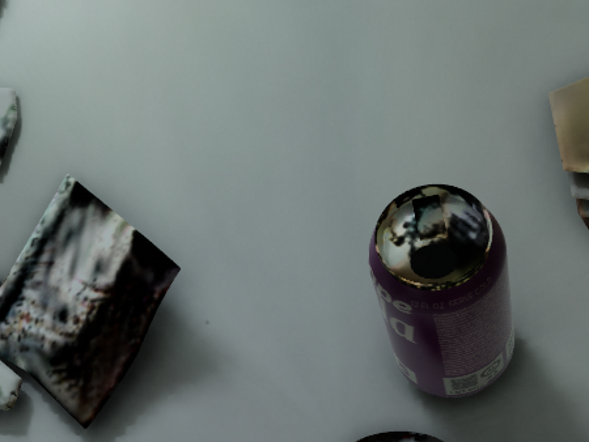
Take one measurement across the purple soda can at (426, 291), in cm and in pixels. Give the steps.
True size: about 6.3 cm
Edge pixels: (377, 296), (509, 285)
Apparent size = sqrt((509 - 377)^2 + (296 - 285)^2) = 132 px
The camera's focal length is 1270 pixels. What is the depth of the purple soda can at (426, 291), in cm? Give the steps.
Distance from the camera = focal length * true size / apparent size = 1270 * 6.3 / 132 = 60.6 cm
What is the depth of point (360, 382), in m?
0.686
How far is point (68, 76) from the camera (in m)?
0.810
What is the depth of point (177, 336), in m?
0.712
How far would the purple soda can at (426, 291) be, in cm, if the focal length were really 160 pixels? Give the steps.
Distance from the camera = focal length * true size / apparent size = 160 * 6.3 / 132 = 7.6 cm
